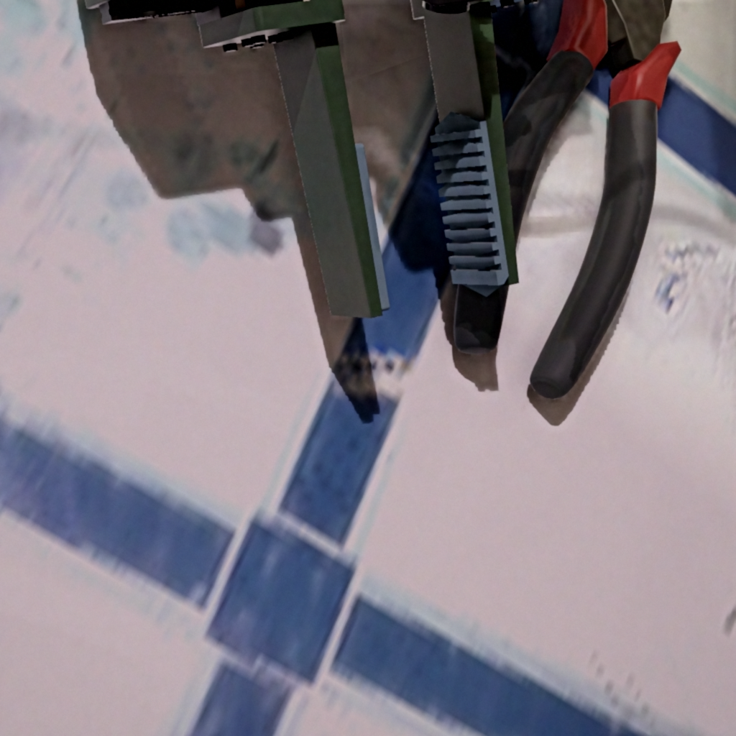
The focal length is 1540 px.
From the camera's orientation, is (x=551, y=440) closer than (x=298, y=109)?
No

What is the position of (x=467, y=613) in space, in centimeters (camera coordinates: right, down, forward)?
(3.1, 7.6, 47.5)

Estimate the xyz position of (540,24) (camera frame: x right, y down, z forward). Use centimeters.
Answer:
(5.8, -11.5, 51.4)

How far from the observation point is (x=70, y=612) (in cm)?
41.5

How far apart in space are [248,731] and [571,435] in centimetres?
14.4

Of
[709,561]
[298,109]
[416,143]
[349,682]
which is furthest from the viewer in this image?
[709,561]

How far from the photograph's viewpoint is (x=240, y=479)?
0.443 metres

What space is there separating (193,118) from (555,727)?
8.61 inches

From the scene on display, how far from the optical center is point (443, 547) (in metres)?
0.474

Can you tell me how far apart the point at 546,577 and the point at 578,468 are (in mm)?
37

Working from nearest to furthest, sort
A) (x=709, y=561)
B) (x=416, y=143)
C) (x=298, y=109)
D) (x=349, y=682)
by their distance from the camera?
1. (x=298, y=109)
2. (x=349, y=682)
3. (x=416, y=143)
4. (x=709, y=561)

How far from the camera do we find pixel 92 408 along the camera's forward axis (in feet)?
1.393

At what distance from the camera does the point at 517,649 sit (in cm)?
48.3

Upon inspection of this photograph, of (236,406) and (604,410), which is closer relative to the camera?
(236,406)

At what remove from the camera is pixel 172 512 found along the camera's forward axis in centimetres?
43.2

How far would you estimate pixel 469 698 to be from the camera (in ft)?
1.549

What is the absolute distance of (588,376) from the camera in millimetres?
508

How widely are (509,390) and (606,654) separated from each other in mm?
91

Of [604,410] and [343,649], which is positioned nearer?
[343,649]

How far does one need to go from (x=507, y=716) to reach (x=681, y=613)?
77mm

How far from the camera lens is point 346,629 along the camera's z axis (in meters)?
0.454

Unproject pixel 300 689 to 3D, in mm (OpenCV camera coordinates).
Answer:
(-20, 93, 445)

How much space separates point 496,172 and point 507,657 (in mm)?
152
